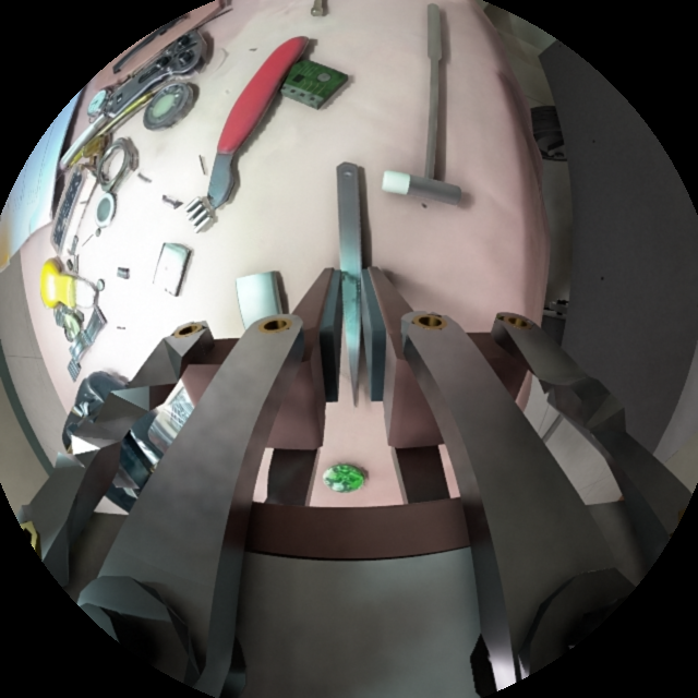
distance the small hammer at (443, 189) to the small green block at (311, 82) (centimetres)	8.1
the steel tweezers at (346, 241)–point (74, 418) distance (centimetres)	27.1
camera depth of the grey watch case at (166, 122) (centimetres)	7.2
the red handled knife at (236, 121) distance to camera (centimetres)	7.5
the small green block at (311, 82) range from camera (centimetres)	7.1
